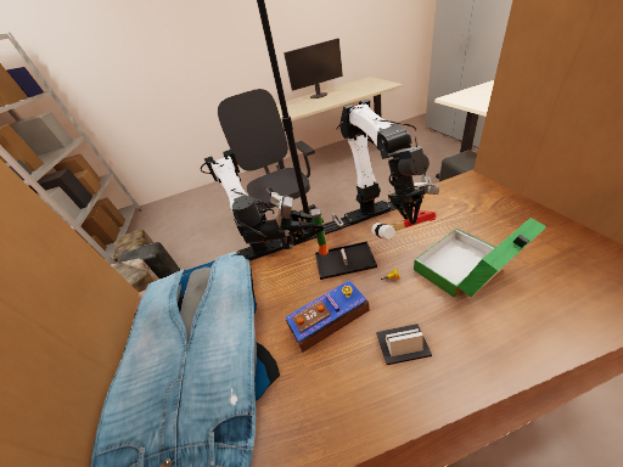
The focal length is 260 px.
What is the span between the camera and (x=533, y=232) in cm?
67.8

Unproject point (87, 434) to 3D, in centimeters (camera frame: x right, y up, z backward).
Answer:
(-54.4, -48.8, -63.4)

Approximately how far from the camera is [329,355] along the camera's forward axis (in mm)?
734

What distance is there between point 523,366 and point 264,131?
2.041m

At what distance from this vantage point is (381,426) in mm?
592

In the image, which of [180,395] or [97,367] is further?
[97,367]

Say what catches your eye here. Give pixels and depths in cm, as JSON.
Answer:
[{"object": "blue cloth", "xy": [261, 373], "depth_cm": 71.9}, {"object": "rectangular block", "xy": [342, 304], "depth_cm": 77.9}, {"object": "green box", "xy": [477, 259], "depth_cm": 87.3}, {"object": "card stand", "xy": [411, 344], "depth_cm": 67.4}, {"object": "tray", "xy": [359, 252], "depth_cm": 100.4}, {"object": "blue jeans", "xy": [164, 415], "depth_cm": 65.5}]

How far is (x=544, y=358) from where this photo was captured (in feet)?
2.073

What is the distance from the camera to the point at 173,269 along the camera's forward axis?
6.934 ft

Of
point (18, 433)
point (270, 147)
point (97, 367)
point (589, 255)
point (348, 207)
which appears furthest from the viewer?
point (348, 207)

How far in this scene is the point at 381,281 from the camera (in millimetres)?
889

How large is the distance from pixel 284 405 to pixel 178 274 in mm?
703

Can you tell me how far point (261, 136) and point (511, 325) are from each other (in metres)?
1.959

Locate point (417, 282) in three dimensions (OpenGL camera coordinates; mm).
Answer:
(349, -162, -858)

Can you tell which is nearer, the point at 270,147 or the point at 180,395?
the point at 180,395

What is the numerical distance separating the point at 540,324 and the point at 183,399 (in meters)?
0.957

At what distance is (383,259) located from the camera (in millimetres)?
960

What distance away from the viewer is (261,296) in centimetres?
93.9
